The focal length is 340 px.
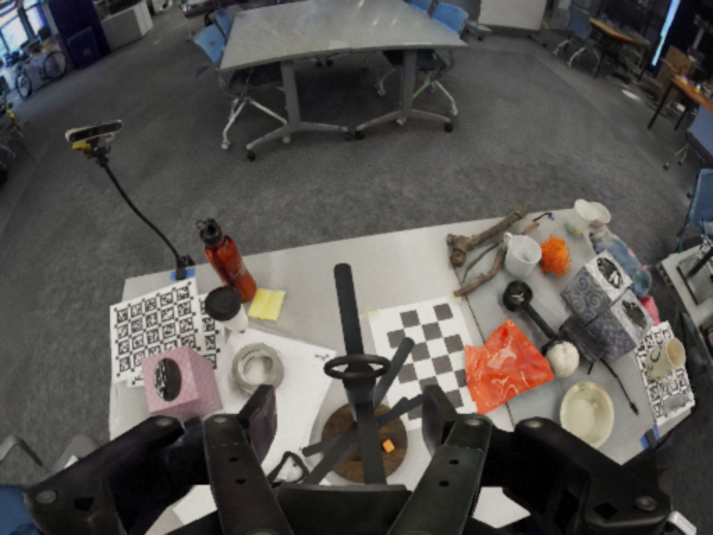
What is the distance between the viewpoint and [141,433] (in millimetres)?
75

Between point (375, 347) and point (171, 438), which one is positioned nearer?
point (171, 438)

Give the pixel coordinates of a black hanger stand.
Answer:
(341, 440)

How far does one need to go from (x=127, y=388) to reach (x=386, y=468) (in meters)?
0.62

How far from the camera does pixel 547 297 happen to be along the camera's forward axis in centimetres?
76.6

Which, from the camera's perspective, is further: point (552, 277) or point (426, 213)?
point (426, 213)

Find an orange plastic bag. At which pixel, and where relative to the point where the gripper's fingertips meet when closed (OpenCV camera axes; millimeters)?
(496, 385), offset (299, 189, 500)

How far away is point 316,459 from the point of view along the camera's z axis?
1.927 feet

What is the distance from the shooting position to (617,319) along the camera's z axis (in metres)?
0.59

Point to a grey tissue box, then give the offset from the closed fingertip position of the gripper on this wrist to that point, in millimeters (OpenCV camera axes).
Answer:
(612, 280), offset (603, -29, 492)

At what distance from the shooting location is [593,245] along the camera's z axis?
2.819 feet

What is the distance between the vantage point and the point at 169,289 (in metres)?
0.79

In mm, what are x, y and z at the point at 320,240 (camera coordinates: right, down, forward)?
(-192, -146, 1809)

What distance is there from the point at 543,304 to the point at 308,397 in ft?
1.98

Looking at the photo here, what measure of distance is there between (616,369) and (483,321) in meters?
0.39

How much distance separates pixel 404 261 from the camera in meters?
0.84

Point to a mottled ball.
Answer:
(560, 364)

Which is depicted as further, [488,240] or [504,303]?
[488,240]

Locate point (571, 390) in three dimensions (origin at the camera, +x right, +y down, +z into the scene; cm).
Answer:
(46.9, 26.9, 59.7)

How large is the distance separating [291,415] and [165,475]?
23.76 inches

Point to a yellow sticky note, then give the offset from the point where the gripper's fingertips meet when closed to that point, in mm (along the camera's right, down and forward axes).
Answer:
(273,298), offset (-192, 13, 633)

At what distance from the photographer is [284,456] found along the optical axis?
1.892ft
